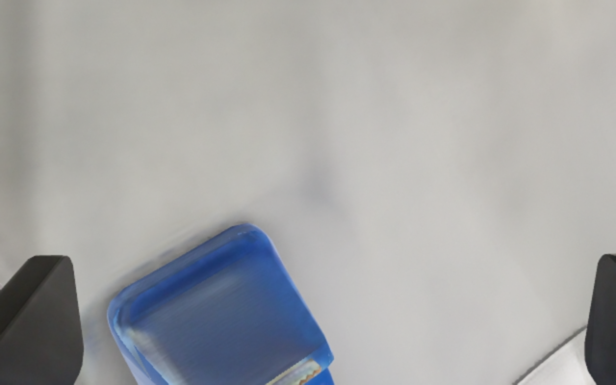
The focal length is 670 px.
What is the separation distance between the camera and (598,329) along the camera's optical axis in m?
0.109

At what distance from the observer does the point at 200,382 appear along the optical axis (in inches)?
8.27

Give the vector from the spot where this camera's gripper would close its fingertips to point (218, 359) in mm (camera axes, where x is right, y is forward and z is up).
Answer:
(-34, 93, -40)

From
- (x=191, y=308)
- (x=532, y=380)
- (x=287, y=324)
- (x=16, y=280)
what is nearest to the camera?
(x=16, y=280)

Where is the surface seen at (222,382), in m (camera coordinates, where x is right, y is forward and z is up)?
(-0.026, 0.207, -0.059)

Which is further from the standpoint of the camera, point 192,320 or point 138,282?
point 138,282

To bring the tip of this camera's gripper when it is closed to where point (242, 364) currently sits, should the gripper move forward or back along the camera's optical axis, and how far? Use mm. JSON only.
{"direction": "forward", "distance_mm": 87}

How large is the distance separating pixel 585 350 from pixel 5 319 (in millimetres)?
92

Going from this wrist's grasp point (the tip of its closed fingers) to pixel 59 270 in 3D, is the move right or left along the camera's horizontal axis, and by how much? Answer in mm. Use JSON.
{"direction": "left", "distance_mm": 43}

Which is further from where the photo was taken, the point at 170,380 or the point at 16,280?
the point at 170,380

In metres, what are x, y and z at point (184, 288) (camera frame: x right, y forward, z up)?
(-0.048, 0.258, -0.037)

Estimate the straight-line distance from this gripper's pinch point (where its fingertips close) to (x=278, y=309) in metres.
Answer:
0.110

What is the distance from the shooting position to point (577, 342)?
1.266ft

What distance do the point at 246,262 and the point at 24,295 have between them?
0.170 m

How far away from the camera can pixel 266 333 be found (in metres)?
0.221

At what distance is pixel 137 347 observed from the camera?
0.777 feet

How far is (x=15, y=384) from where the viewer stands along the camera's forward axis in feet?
0.286

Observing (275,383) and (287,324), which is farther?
(287,324)

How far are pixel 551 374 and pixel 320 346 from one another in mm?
224

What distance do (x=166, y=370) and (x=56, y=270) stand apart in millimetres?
128

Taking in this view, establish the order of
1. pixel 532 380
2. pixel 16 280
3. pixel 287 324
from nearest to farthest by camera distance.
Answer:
pixel 16 280, pixel 287 324, pixel 532 380

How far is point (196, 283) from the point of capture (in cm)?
25.9

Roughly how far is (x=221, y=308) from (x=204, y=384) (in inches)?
1.47

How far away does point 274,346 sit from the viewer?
214mm

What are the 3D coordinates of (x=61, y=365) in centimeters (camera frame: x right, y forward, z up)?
(-3.8, 10.4, -2.7)

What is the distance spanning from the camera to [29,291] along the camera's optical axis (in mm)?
94
